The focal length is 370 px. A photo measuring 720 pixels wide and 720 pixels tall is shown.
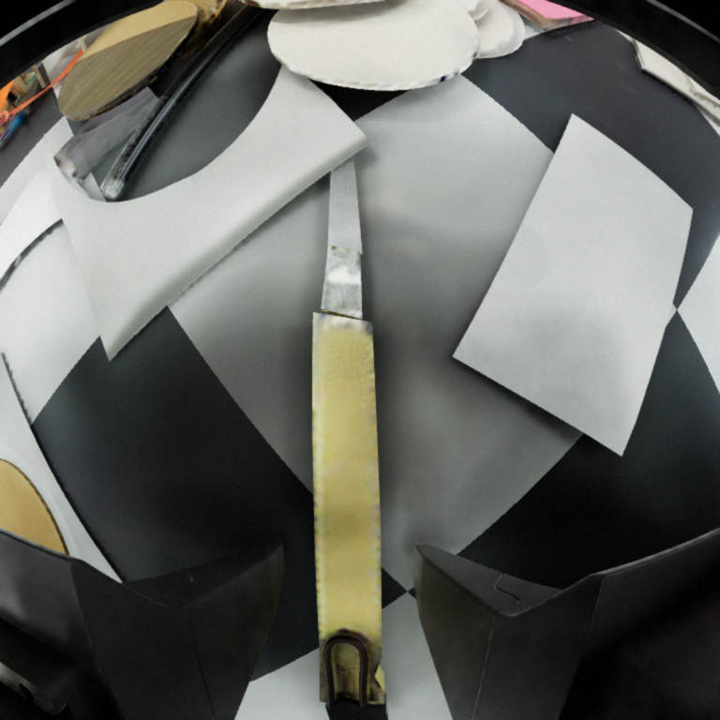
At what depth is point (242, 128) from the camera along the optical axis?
0.11 m

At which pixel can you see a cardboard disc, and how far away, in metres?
[126,42], 0.098 metres

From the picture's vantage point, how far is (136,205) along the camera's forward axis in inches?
4.19

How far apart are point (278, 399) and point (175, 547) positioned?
0.06 metres

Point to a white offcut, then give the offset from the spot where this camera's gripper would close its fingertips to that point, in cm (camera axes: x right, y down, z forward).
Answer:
[245, 186], offset (-3.3, -11.2, 1.3)

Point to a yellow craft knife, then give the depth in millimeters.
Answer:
(332,420), 91 millimeters

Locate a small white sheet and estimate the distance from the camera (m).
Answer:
(574, 353), 0.099 m

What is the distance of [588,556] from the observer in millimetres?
98

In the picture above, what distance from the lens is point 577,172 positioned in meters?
0.10

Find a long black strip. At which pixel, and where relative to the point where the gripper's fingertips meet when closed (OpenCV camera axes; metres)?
(188, 76), offset (-0.065, -0.169, 0.014)

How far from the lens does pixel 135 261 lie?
0.346ft

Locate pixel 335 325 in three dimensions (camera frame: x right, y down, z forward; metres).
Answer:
(-0.006, -0.009, 0.093)

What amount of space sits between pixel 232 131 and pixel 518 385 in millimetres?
129

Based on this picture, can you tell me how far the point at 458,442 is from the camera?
101 mm

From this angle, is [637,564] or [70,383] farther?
[70,383]

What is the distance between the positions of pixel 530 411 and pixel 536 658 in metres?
0.08

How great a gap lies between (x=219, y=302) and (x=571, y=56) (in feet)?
0.63

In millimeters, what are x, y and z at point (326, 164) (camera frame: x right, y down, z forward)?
(-10, -59, 101)

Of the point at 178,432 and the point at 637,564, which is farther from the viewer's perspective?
the point at 178,432

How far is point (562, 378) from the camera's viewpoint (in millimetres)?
98

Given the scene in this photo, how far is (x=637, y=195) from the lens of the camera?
0.10m
